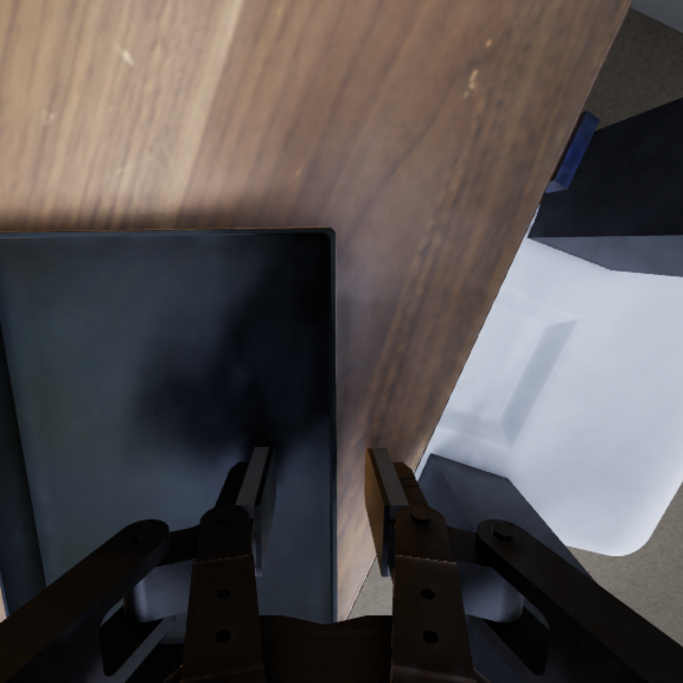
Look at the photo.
In the wrist camera image, what side-to-side and up-down translation aligns the tool tip with the point at (256, 327)? Use millimetres.
left 22 millimeters and up 51 millimeters

How far is it, along the gripper's heading, from the fingertips to the point at (256, 327)? Use millimetres.
~11 millimeters

pointing at the point at (319, 106): required horizontal and vertical move
Use millimetres.
left 1 millimeter and up 120 millimeters

What is the forward (approach-axis) distance from the jaw tips to the point at (319, 106)? Use millimetres.
~15 millimeters

